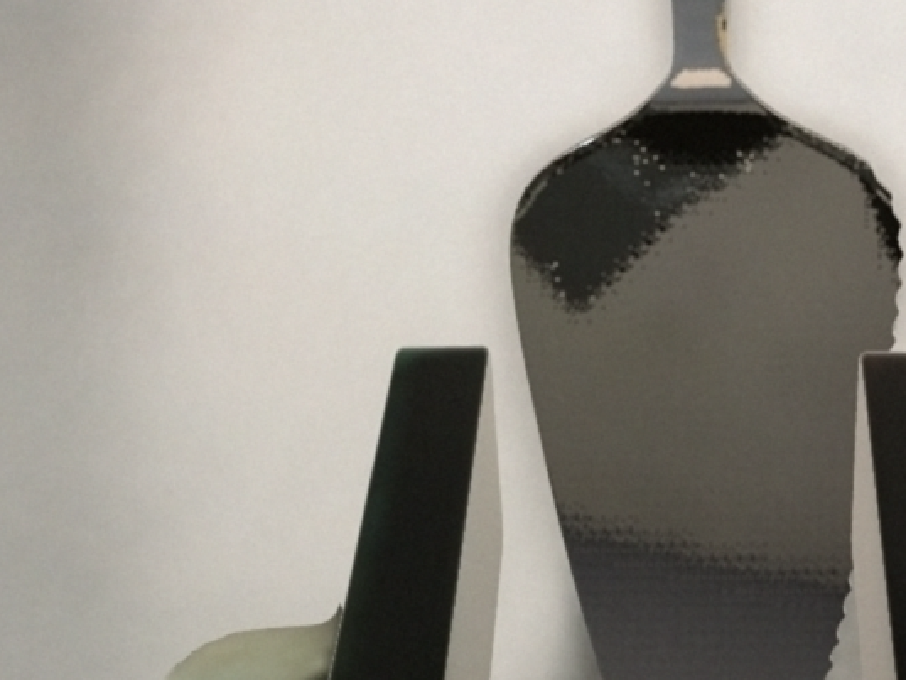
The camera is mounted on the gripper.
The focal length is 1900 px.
Q1. Estimate how far from the lens the metal cake server at (783, 242) is. Reply in plain English.
A1. Around 22.7 cm.

Q2. Is the metal cake server at (783, 242) right of the gripper or left of it? Reply in plain English.
A2. Confirmed: right.

